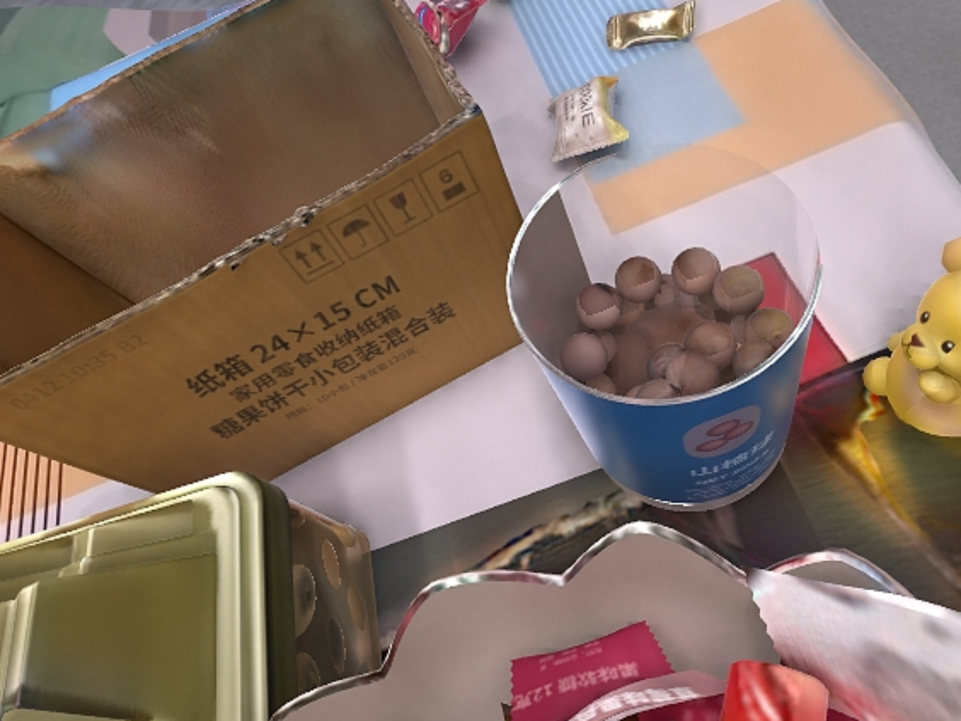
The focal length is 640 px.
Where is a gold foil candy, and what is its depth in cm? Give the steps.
Pixel: (672, 23)
Edge pixels: (605, 35), (694, 18)
Size in the image = √((694 − 605)² + (35 − 18)²) = 91 px
Physical size ≈ 6.2 cm
Distance = focal length × physical size / size in the image = 640 × 6.2 / 91 = 43.6 cm
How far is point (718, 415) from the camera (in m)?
0.199
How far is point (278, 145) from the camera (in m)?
0.369
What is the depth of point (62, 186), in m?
0.339
